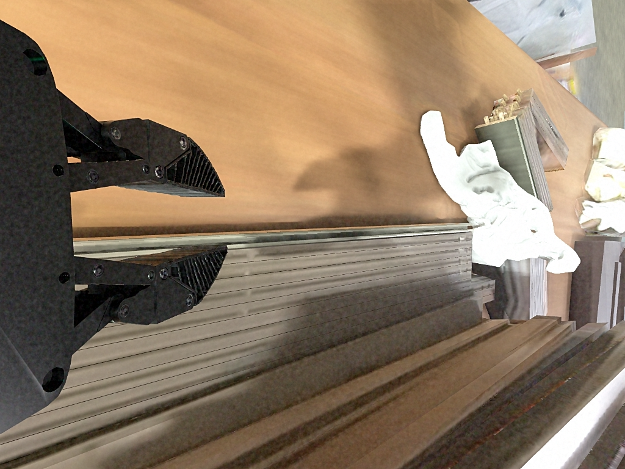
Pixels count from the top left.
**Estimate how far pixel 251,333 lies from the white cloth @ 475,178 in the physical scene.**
41.8 centimeters

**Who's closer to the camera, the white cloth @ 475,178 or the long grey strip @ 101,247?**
the long grey strip

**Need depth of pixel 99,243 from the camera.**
19.1 centimeters

